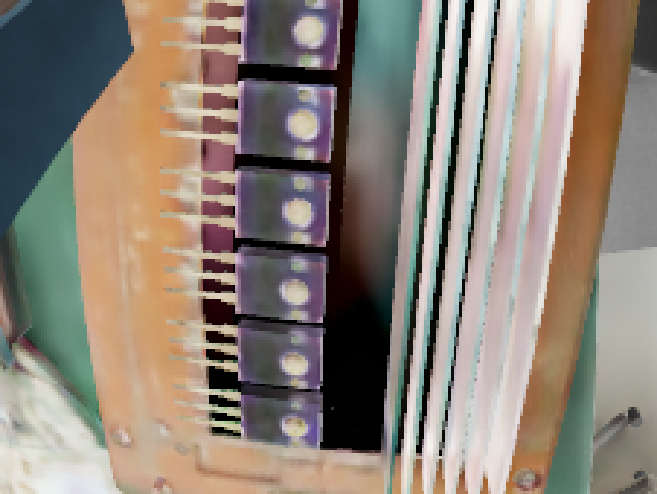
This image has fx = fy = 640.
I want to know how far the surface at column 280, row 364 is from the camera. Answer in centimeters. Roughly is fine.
Estimated at 16 centimeters.
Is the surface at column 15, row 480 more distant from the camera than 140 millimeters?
Yes.
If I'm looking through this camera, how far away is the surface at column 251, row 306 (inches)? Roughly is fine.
About 6 inches from the camera.
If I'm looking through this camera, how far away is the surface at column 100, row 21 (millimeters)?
88 millimeters or so.
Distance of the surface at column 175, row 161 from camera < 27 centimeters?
Yes.
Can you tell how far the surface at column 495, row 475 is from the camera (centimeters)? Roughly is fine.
The camera is 16 centimeters from the surface at column 495, row 475.
